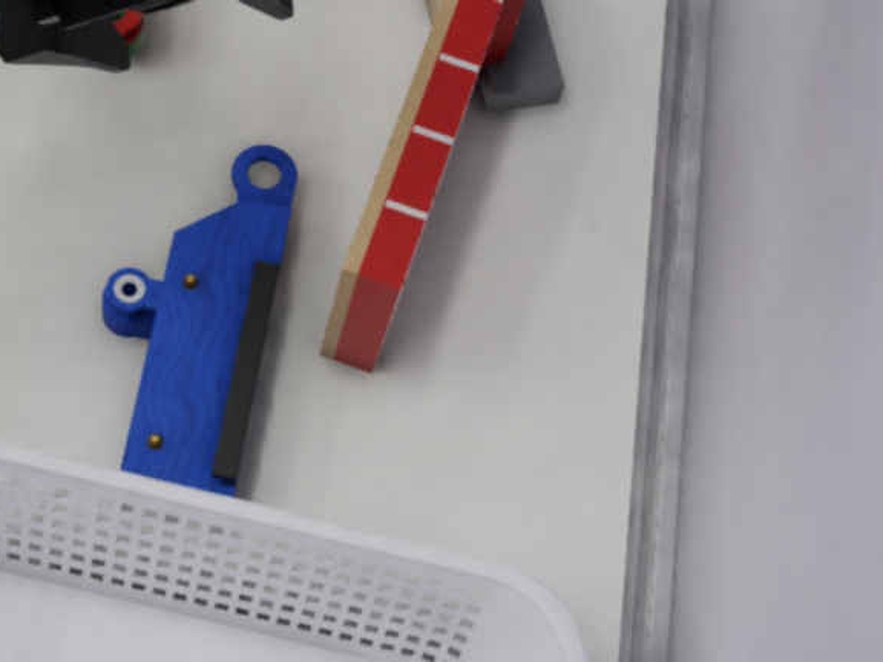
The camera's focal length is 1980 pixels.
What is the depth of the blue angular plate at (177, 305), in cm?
103.7
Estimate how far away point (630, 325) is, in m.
1.089
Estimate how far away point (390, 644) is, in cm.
97.5
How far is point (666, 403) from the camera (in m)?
1.090
